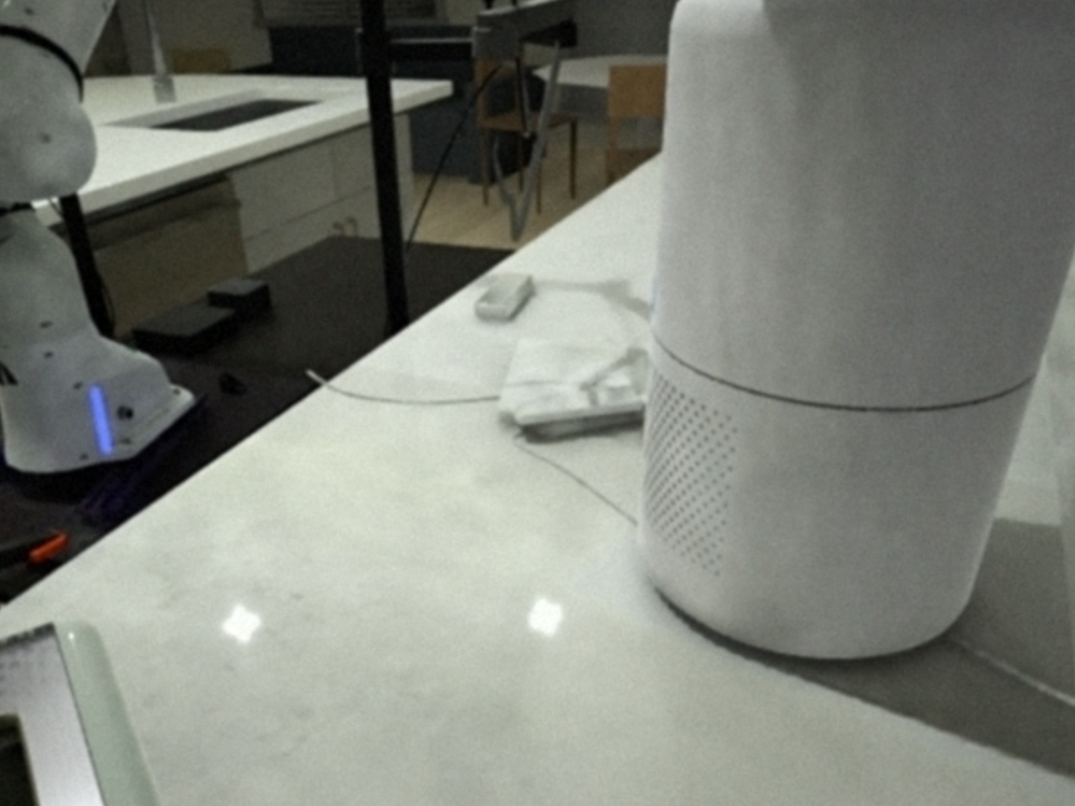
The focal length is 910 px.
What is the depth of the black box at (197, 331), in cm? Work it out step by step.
Actual size: about 14.4 cm
Endpoints: (137, 324), (232, 335)
Size in pixels = sqrt((232 - 137)^2 + (335 - 324)^2) = 96 px
Distance = focal length * actual size / size in pixels = 910 * 14.4 / 96 = 136.5 cm
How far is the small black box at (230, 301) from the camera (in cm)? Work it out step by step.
Actual size: about 10.3 cm
Endpoints: (207, 301), (270, 301)
Size in pixels = 270 - 207 = 63 px
Distance = focal length * actual size / size in pixels = 910 * 10.3 / 63 = 148.8 cm
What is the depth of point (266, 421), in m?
1.156
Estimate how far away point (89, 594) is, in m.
0.635
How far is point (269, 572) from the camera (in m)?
0.649
